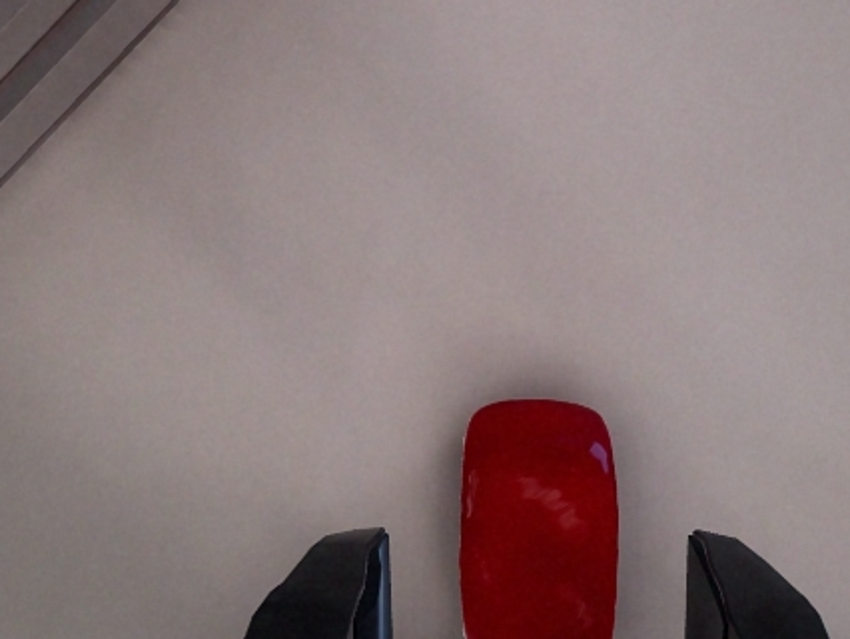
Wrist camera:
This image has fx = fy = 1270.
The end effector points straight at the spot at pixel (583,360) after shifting 1.3 cm to the right and 2.6 cm up.
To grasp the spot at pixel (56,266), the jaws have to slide left.
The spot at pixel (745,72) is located 11.2 cm from the end effector's fingertips.
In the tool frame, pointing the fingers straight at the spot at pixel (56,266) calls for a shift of 9.5 cm to the left and 4.5 cm up.
